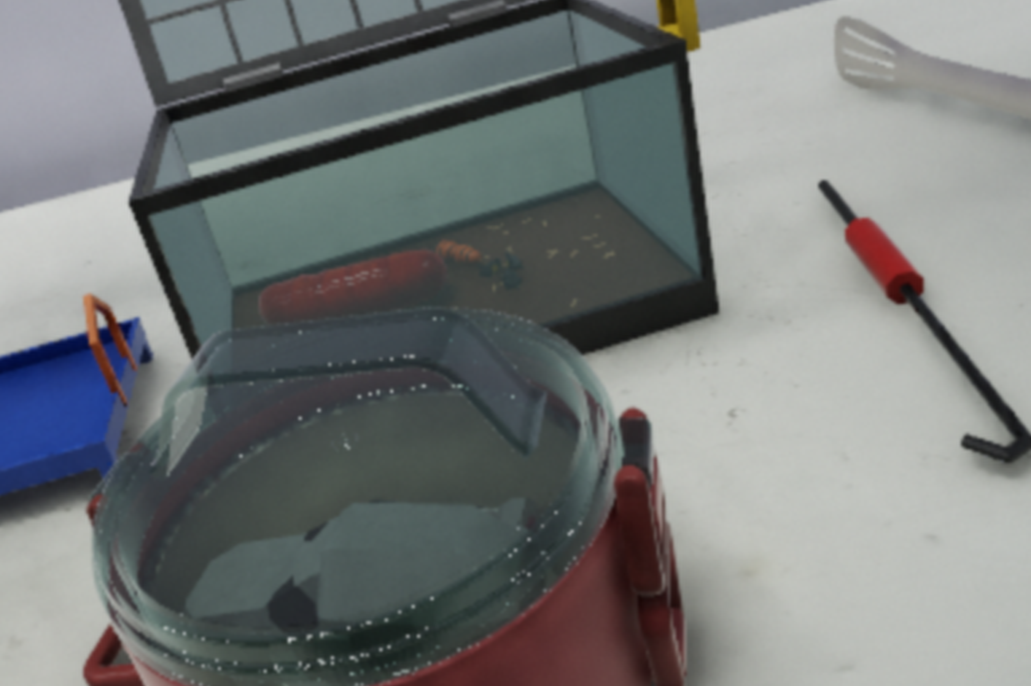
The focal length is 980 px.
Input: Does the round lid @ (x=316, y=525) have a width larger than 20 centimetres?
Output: No
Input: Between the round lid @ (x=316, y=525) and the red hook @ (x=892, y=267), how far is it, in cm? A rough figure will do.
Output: 29
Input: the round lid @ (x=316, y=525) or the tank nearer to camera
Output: round lid
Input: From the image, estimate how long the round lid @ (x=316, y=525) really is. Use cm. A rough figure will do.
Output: 15
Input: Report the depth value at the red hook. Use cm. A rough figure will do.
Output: 41
